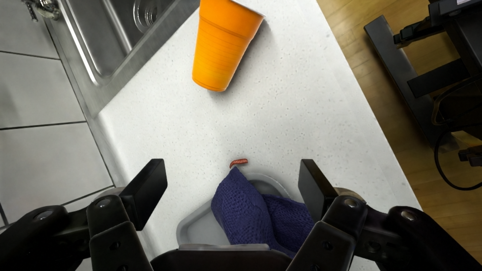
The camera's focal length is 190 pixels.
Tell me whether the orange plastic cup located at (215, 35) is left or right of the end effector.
Left
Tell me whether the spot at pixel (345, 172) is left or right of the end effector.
Right
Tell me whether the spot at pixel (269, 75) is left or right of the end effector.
Right
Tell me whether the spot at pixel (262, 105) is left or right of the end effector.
Right
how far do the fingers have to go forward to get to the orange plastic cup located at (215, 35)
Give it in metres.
0.154 m
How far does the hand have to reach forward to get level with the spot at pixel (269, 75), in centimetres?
18.9 cm
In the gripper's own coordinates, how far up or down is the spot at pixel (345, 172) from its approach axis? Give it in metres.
0.080 m down
